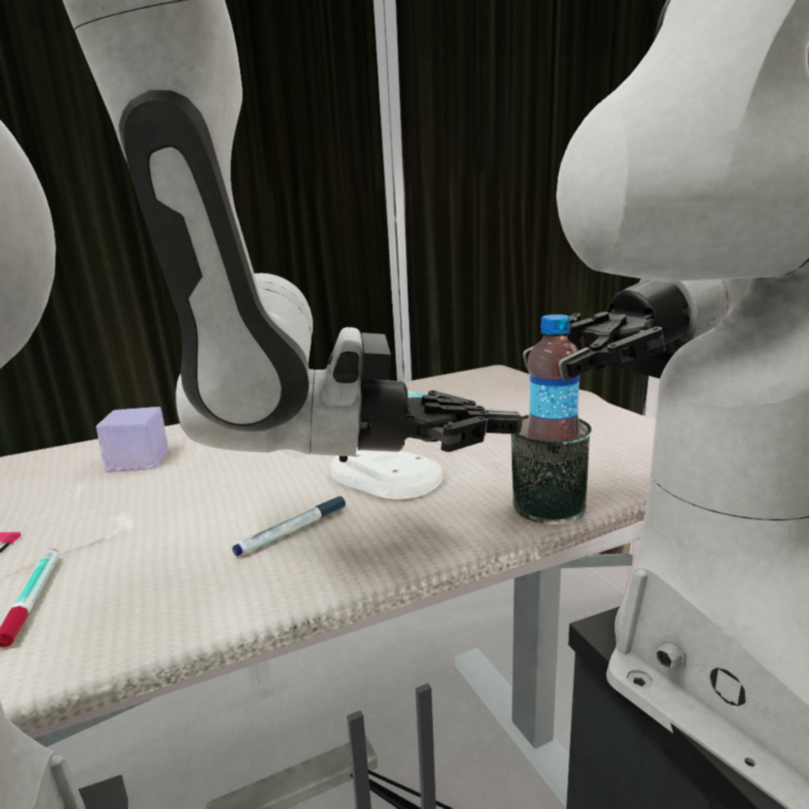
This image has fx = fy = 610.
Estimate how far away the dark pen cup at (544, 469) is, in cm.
66.7
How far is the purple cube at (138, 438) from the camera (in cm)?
85.2
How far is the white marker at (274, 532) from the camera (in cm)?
68.0
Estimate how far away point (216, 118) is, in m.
0.43
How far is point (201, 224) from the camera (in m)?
0.43
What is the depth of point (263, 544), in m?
0.65
